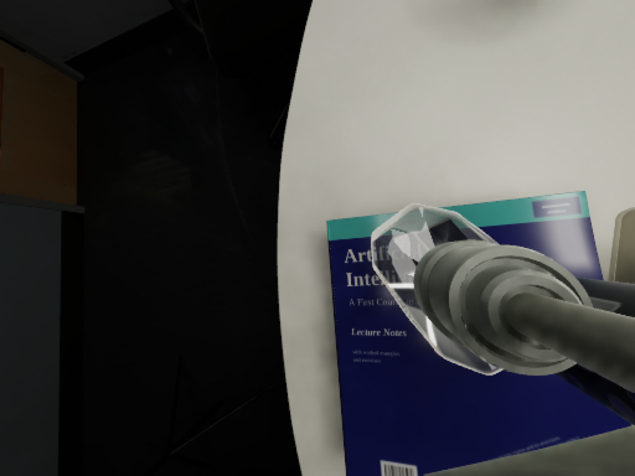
Pixel (120, 198) sits deeper in the scene than pixel (563, 201), by 116.3 cm.
Between pixel (378, 72) and pixel (191, 86), the object deeper in the scene is pixel (191, 86).
Pixel (497, 441) has a depth from the camera of 14.8 cm.
Pixel (120, 198) lies at a distance from pixel (176, 83) of about 78.5 cm.
The distance from the camera to pixel (176, 83) is 125.7 cm.
From where the picture was taken, pixel (380, 48) is about 23.4 cm away.
Going straight from pixel (378, 72) to pixel (497, 441) covers 34.3 cm.
